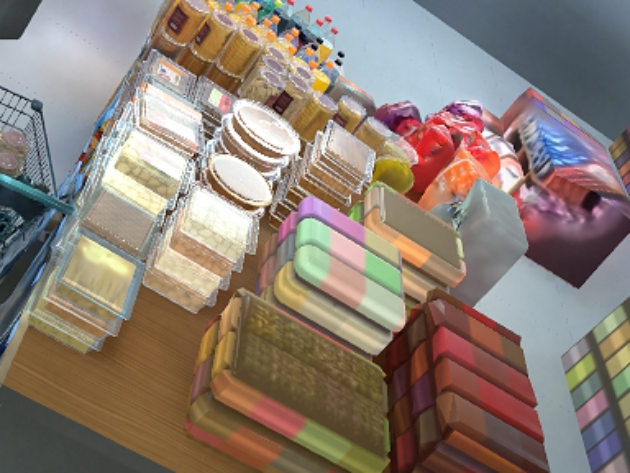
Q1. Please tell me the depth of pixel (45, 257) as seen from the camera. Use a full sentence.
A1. The camera sees pixel (45, 257) at a depth of 3.18 m.

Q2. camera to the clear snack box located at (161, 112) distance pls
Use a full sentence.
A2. The range from the camera to the clear snack box located at (161, 112) is 3.12 m.

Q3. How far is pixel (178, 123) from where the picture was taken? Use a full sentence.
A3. The distance between the lens and pixel (178, 123) is 3.12 m.

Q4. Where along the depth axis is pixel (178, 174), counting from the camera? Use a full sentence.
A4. Along the camera's viewing axis, pixel (178, 174) is 2.93 m out.

